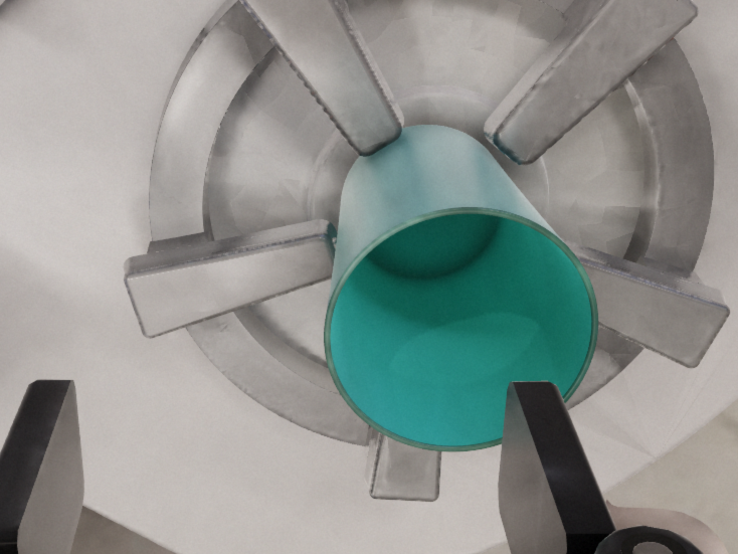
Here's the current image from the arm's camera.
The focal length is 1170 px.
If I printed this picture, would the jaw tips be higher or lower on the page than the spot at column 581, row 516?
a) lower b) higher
b

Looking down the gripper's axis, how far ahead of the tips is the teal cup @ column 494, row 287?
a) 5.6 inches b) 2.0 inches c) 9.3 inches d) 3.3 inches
d

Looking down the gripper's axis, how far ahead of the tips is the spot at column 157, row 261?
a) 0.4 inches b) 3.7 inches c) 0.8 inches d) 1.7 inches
b

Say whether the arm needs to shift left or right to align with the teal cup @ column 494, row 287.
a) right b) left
a

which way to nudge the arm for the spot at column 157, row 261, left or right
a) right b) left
b

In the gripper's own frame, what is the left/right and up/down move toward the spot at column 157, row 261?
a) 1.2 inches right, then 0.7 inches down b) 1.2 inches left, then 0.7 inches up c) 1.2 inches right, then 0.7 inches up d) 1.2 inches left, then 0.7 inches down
d

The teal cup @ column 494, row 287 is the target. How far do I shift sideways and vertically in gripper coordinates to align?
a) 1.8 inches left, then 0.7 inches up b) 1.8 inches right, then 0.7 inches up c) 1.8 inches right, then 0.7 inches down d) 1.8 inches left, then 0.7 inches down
c

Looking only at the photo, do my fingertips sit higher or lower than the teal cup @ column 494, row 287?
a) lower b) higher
a

